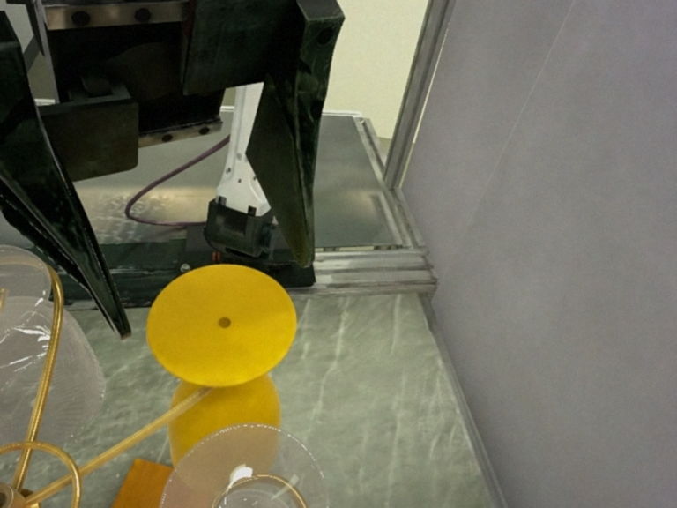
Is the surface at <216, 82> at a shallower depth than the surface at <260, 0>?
No
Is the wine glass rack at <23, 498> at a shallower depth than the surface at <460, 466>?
Yes
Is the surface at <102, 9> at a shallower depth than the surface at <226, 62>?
Yes
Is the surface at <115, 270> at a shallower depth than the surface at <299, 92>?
No
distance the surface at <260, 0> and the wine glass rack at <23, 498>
0.227 meters
